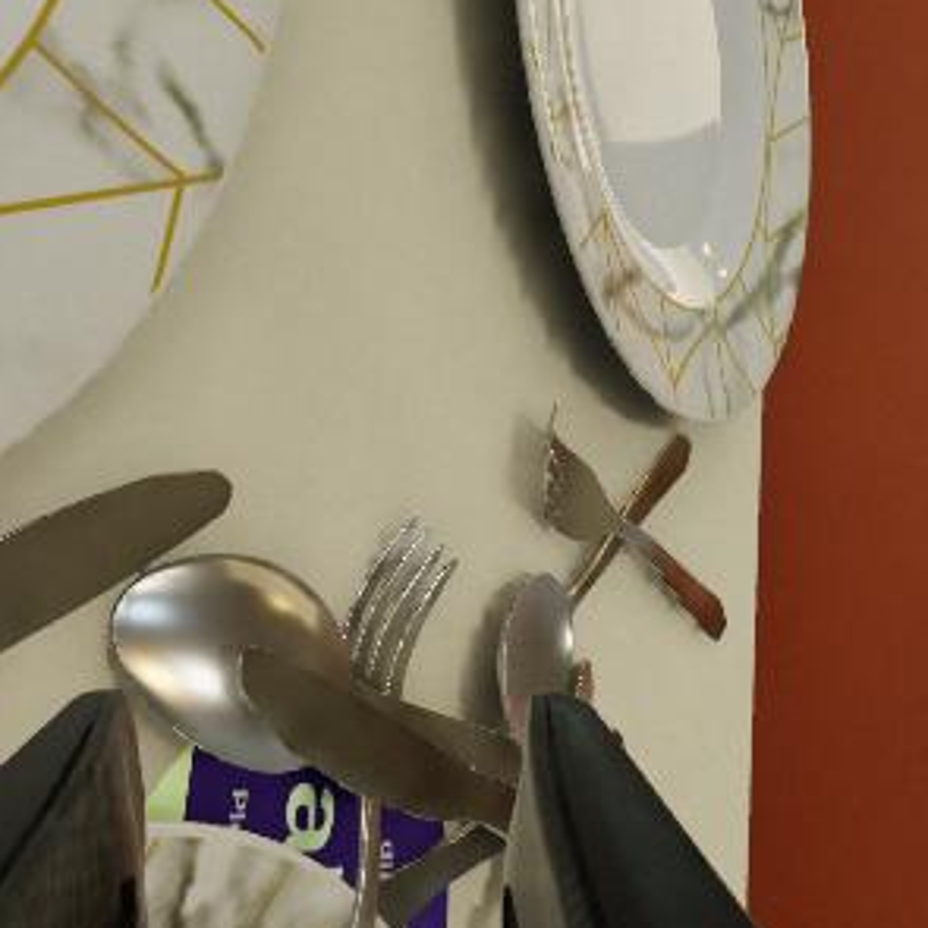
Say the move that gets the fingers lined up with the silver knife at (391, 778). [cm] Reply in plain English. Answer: Just 0.4 cm to the right and 12.4 cm down.
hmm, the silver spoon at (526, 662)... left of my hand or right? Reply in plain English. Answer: I'd say right.
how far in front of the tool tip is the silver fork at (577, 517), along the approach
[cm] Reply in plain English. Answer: About 22.7 cm.
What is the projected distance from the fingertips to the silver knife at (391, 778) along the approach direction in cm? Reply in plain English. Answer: About 11.4 cm along the axis.
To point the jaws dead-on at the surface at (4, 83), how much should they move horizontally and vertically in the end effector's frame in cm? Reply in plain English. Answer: Just 5.1 cm to the left and 1.8 cm up.
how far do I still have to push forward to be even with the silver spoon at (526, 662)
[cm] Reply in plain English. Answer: Still 18.5 cm.
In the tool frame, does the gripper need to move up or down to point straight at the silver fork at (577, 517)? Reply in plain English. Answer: To aim directly at the silver fork at (577, 517), the end effector must shift, in its own frame, down.
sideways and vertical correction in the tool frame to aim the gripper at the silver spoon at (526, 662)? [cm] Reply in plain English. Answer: To center the silver spoon at (526, 662) on the tool axis, the gripper moves 4.0 cm to the right and 15.7 cm down.
